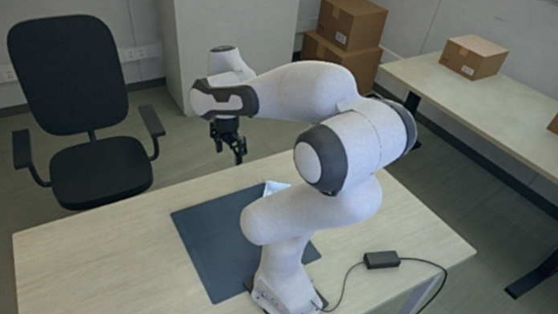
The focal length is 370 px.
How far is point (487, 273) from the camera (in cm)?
209.2
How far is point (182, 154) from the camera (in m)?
2.72
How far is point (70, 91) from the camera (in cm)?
180.3
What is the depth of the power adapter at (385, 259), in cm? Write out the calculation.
Physical span: about 11.3 cm
Endpoints: (365, 261), (399, 258)
Span in pixels = sqrt((399 - 365)^2 + (261 - 258)^2) = 34 px
Distance = focal length * physical span / span in pixels = 370 * 11.3 / 34 = 123.0 cm
